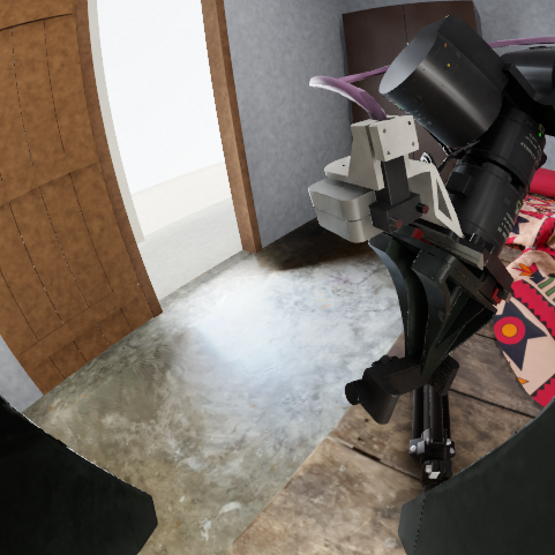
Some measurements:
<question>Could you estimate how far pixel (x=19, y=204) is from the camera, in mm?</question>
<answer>About 949 mm</answer>
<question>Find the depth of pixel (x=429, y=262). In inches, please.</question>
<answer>About 5.9 in</answer>
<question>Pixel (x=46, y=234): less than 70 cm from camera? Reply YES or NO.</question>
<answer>NO</answer>
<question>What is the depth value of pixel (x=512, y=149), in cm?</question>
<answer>About 14.4 cm</answer>
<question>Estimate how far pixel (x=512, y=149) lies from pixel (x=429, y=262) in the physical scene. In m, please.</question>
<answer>About 0.101 m</answer>
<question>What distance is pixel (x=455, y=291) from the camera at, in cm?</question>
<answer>About 16.4 cm</answer>
